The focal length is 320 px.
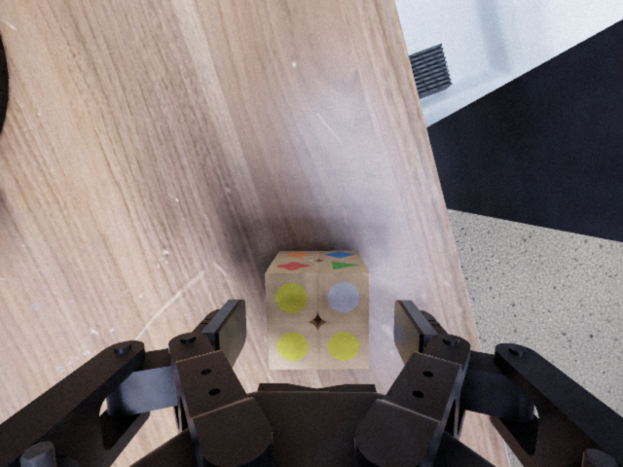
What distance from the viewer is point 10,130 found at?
7.53 inches

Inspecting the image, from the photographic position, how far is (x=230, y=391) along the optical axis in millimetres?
71

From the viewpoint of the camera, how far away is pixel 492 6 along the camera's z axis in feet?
2.004

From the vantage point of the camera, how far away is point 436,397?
6.8 centimetres

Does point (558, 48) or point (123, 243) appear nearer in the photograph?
point (123, 243)

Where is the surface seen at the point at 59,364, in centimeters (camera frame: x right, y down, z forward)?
(-16.8, 8.7, 21.4)

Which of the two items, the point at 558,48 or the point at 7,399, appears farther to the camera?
the point at 558,48

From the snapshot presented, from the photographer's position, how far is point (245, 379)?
211 mm

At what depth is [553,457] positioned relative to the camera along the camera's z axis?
0.073m

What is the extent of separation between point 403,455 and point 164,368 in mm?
78

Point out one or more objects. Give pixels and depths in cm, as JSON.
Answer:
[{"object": "wooden puzzle cube", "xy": [318, 296], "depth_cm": 14.9}]

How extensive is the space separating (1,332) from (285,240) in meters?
0.198

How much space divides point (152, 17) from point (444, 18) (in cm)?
66.4

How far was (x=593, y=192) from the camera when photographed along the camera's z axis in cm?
23.1

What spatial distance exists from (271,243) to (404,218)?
0.273 feet

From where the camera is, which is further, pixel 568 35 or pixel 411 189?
pixel 568 35

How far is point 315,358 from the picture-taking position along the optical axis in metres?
0.154

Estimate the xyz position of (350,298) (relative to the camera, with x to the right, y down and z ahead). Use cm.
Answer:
(1.9, 3.1, 14.8)
